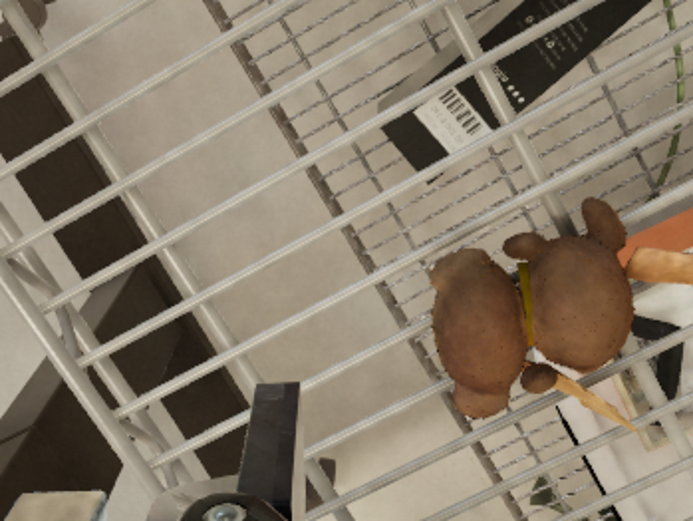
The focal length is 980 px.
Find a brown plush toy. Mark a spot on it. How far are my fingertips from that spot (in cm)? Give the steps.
Where the fingertips would meet: at (514, 405), depth: about 17.0 cm
Brown plush toy: at (495, 321), depth: about 25.9 cm
Forward = object depth - fingertip depth = 25.9 - 17.0 = 8.9 cm
Right of the fingertips: about 1.1 cm
Down from the fingertips: about -0.7 cm
Distance = sqrt(forward^2 + right^2 + down^2) = sqrt(8.9^2 + 1.1^2 + (-0.7)^2) = 9.0 cm
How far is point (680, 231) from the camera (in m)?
0.685
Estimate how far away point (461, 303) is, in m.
0.262
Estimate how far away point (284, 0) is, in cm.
26.3
